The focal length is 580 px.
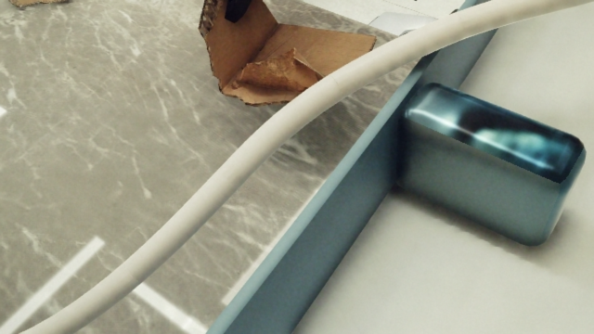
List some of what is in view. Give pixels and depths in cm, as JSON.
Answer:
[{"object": "white cable", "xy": [77, 319], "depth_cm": 17.4}]

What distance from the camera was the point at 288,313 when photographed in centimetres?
15.8

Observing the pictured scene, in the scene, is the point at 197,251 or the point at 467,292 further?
the point at 197,251

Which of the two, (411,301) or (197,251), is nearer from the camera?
(411,301)

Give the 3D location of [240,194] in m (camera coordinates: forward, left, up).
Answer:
(0.379, 0.036, -0.018)

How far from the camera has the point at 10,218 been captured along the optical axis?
385mm

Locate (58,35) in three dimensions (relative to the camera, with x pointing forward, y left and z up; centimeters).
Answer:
(50.7, 20.6, 11.4)

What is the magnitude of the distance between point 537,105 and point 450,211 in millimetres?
57

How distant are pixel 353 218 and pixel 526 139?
0.053 meters

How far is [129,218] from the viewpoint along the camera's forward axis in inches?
14.78

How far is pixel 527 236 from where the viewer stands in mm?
170

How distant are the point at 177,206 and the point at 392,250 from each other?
0.740 feet

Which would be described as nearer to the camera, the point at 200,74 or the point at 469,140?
the point at 469,140

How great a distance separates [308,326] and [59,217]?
0.874 feet

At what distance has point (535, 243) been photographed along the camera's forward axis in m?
0.172

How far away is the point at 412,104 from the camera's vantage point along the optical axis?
0.172 m

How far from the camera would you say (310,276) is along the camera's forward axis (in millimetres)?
162

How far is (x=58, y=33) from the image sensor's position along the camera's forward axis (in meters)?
0.508
